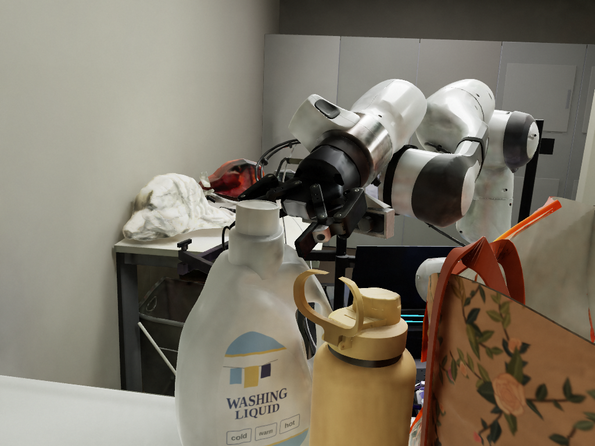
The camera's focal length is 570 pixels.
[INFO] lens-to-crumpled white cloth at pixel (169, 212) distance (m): 2.19
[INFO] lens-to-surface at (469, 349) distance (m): 0.36
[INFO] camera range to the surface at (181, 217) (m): 2.22
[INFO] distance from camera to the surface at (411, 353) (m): 1.69
